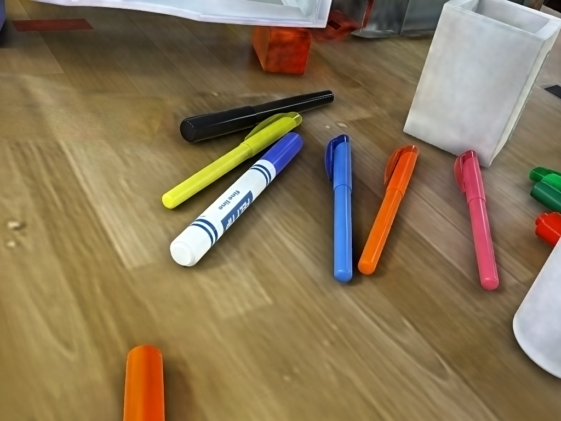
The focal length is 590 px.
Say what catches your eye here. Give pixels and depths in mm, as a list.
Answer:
- orange marker [367, 257]: 294 mm
- pink marker [490, 282]: 301 mm
- white marker [201, 231]: 280 mm
- white square pen holder [499, 57]: 377 mm

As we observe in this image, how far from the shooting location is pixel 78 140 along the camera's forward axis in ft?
1.147

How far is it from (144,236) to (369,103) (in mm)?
243

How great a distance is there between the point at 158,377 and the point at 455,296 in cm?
15.9

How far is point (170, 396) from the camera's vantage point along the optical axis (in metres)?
0.222

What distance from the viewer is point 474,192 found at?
1.192 ft

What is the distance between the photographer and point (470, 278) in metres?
0.313

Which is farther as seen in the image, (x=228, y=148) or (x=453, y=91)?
(x=453, y=91)

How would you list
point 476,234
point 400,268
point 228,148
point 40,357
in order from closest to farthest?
point 40,357
point 400,268
point 476,234
point 228,148

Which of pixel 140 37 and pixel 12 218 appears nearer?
pixel 12 218

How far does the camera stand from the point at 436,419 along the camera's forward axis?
0.774ft

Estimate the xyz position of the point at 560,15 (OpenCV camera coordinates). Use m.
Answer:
(0.388, -0.270, 0.814)

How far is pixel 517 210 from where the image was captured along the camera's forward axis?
0.377m

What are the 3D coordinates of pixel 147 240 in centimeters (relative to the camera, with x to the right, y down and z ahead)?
(-6.6, 1.5, 29.0)

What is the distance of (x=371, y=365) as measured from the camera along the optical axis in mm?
252

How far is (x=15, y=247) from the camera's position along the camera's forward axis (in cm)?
27.0

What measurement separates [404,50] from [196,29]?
20.4 centimetres

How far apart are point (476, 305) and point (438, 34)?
191mm
